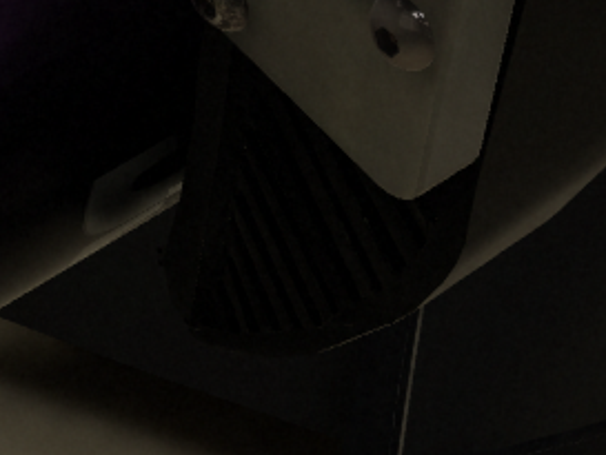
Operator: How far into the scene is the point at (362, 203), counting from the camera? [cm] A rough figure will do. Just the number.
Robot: 44
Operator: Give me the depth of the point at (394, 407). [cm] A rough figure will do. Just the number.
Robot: 82
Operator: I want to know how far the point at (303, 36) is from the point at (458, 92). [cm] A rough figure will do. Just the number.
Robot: 2
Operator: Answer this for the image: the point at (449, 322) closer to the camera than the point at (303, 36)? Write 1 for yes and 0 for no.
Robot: 0
